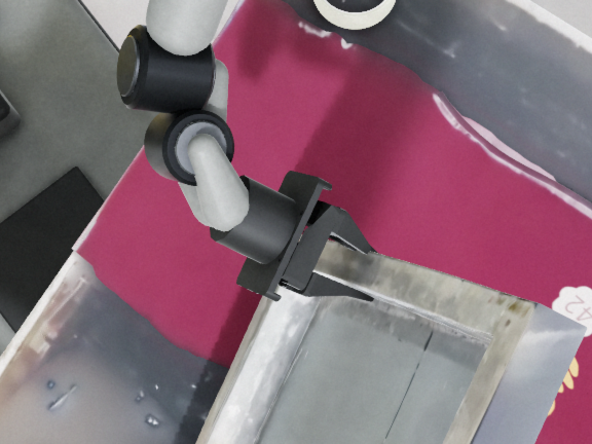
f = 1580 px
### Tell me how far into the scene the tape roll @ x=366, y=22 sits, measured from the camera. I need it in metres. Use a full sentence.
The distance from the camera to the tape roll @ x=366, y=22 comes out to 1.52 m.

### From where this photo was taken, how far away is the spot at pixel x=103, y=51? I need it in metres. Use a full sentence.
From the lens, the spot at pixel x=103, y=51 is about 2.15 m away.

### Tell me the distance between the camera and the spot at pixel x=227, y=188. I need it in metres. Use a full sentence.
The spot at pixel x=227, y=188 sits 1.19 m from the camera.

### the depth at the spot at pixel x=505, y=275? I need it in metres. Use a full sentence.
From the look of it, the spot at pixel x=505, y=275 is 1.51 m from the camera.

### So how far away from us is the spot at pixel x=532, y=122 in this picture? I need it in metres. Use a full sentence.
The camera sees the spot at pixel x=532, y=122 at a depth of 1.53 m.

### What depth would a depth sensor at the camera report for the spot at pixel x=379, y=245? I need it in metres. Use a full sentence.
From the look of it, the spot at pixel x=379, y=245 is 1.52 m from the camera.

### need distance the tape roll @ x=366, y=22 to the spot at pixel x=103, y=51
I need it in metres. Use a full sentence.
A straight line from the tape roll @ x=366, y=22 to the spot at pixel x=103, y=51 would be 0.71 m long.

